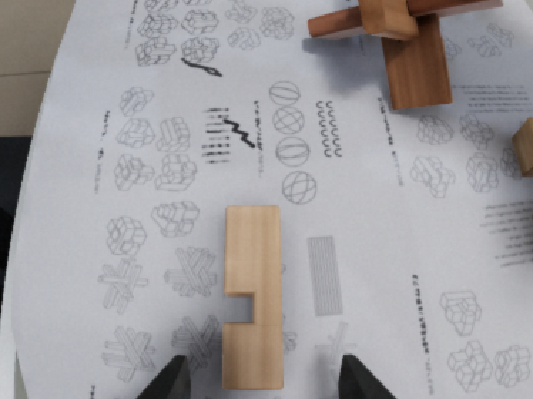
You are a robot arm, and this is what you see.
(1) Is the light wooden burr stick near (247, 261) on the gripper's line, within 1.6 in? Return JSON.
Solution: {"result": true}
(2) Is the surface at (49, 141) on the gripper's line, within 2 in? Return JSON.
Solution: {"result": false}
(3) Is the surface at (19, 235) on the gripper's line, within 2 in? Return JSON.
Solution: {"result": false}
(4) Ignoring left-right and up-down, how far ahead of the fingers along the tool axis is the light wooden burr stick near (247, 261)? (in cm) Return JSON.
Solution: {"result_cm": 3.3}
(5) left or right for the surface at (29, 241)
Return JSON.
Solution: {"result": "left"}
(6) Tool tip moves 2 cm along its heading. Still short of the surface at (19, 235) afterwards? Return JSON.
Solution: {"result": true}
